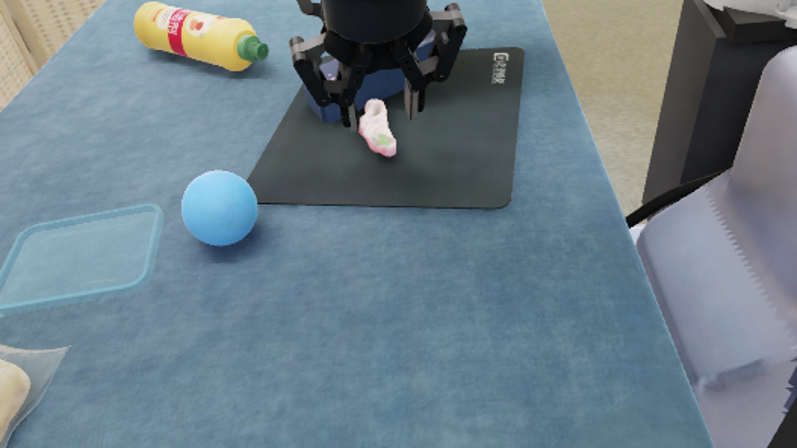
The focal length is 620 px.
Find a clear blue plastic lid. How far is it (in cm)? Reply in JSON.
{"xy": [102, 273], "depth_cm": 52.1}
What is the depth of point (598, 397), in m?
0.368
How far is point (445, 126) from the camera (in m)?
0.608
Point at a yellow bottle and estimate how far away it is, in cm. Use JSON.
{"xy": [217, 41], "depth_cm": 74.4}
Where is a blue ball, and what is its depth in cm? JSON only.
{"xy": [227, 196], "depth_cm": 49.2}
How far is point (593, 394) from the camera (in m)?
0.370
